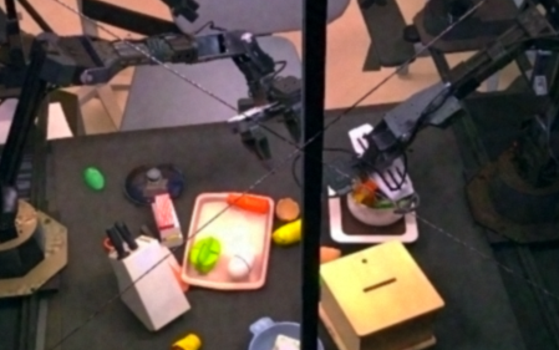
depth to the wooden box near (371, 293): 1.5 m
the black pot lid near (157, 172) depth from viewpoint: 1.8 m
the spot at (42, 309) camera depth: 1.6 m
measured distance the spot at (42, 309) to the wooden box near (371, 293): 0.6 m
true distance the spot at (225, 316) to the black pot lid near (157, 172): 0.3 m
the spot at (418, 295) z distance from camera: 1.5 m
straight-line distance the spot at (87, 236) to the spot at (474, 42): 0.9 m
